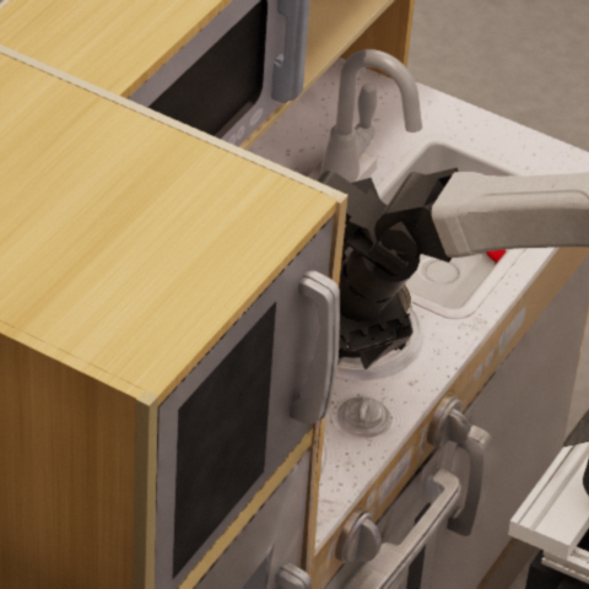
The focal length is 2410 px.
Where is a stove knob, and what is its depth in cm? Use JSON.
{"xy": [357, 412], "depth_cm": 242.1}
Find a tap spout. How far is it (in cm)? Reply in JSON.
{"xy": [414, 120], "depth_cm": 256.7}
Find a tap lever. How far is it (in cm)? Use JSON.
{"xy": [369, 102], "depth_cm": 265.8}
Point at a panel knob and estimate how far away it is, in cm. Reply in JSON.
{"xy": [452, 420], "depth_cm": 248.9}
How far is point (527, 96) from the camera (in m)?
3.810
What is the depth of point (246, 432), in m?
2.015
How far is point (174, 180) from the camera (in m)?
1.994
